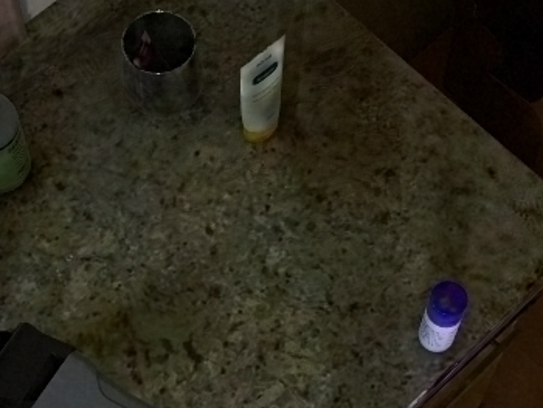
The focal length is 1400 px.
**What's the extra depth of the spot at pixel column 537, row 148 beyond the spot at pixel column 168, row 267?**
About 0.87 m.

**What distance is the spot at pixel column 442, row 287 from the camera at?**
About 1.33 m.

**distance from the white lotion tube at column 266, row 86 to the metal cup at column 169, row 93?**
About 0.11 m.

**Which has more distance from the camera: the spot at pixel column 438, row 51 or the spot at pixel column 14, row 186?**
The spot at pixel column 438, row 51.

**How far away does the white lotion tube at column 266, row 86 sit from the point where this was shot?**
About 1.43 m.

**Is the separation between the metal cup at column 169, row 93 and the camera under 0.7 m? Return a boolean.**
False

**What's the distance to the spot at pixel column 114, row 123 from the camera position?**
About 1.53 m.

